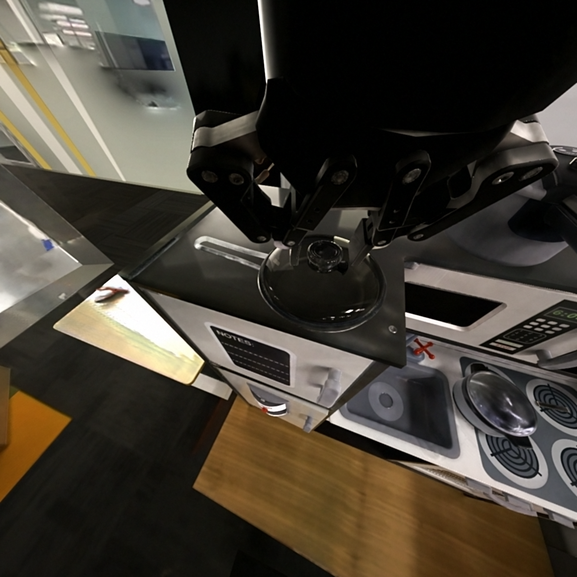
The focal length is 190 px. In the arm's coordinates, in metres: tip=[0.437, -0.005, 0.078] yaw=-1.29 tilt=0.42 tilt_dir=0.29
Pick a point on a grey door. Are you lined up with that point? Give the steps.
Grey door: at (271, 403)
Going straight down, the gripper lands at: (321, 263)
Offset right in the image ≈ -0.075 m
Offset up in the image ≈ -0.049 m
Image right, in the arm's axes = (cos(yaw), sin(yaw)) = (cos(-1.29), sin(-1.29)) = (0.277, -0.961)
Image up, in the arm's axes = (-sin(yaw), cos(yaw)) = (0.961, 0.277)
Move = offset right × image right + offset up × image up = -0.075 × (0.277, -0.961) + (-0.049) × (0.961, 0.277) = (-0.068, 0.059) m
New position = tip + move = (0.437, -0.005) + (-0.068, 0.059) = (0.369, 0.054) m
Distance to move = √((-0.068)² + 0.059²) = 0.090 m
Lined up (within 0.02 m)? 0.090 ≥ 0.02, so no
